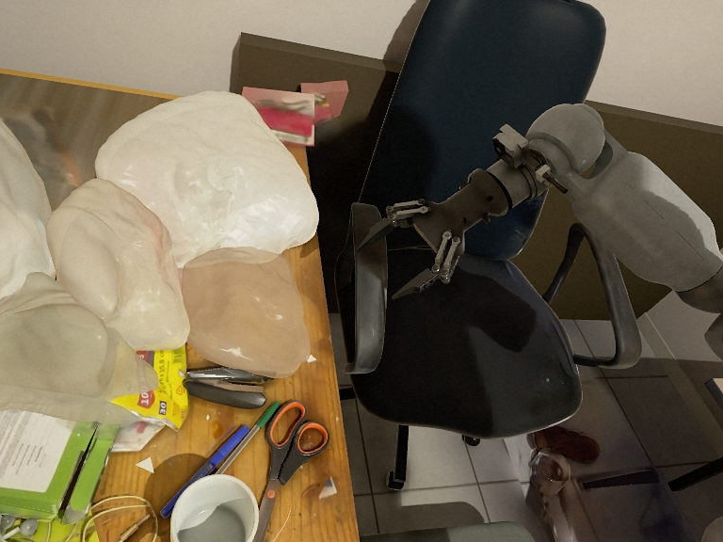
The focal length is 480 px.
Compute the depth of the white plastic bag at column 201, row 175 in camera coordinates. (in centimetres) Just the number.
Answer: 75.7
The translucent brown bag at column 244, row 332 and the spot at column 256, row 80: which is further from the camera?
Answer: spot at column 256, row 80
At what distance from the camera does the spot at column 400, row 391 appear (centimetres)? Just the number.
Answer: 102.4
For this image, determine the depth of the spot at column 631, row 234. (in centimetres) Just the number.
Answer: 61.8
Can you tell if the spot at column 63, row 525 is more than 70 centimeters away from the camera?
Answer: No.
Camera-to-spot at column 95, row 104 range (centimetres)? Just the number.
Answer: 98.1
